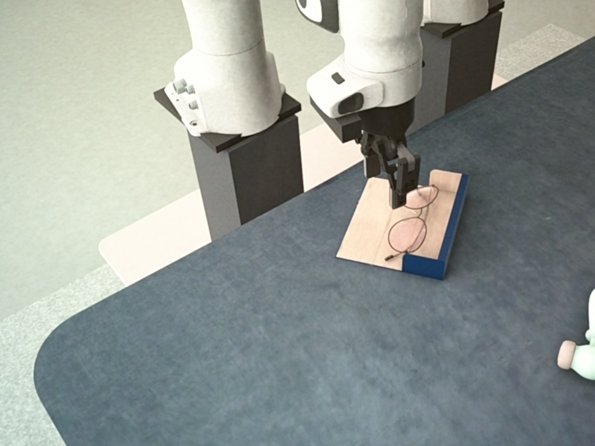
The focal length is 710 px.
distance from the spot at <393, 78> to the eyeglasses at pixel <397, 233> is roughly 24.3 cm
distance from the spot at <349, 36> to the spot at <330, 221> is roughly 30.2 cm
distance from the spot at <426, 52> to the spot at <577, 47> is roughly 27.9 cm
